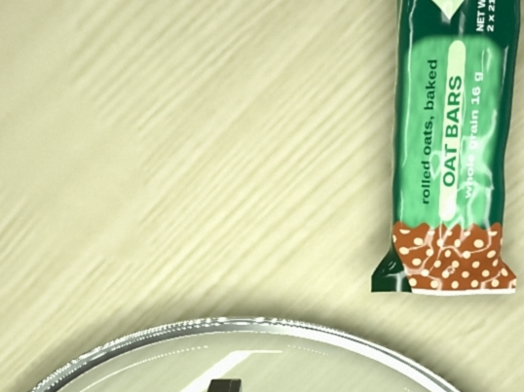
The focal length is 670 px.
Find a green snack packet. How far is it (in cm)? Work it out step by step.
Position in the image: (437, 50)
Endpoints: (390, 139), (507, 141)
Apparent span = sqrt((507 - 390)**2 + (141 - 139)**2) = 117 px
Actual span ~ 4.1 cm
Depth = focal length * actual span / apparent span = 670 * 4.1 / 117 = 23.5 cm
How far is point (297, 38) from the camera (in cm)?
25.2
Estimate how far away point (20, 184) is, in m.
0.27
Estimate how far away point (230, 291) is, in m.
0.28
